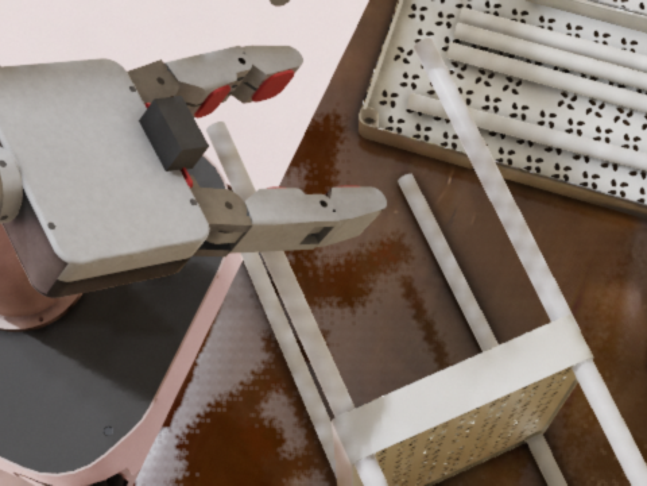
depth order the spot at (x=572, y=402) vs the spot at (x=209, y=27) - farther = the spot at (x=209, y=27)
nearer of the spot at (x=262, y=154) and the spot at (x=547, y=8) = the spot at (x=547, y=8)
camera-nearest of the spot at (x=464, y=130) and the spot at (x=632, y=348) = the spot at (x=464, y=130)
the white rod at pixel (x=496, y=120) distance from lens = 146 centimeters
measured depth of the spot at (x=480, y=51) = 148 centimeters
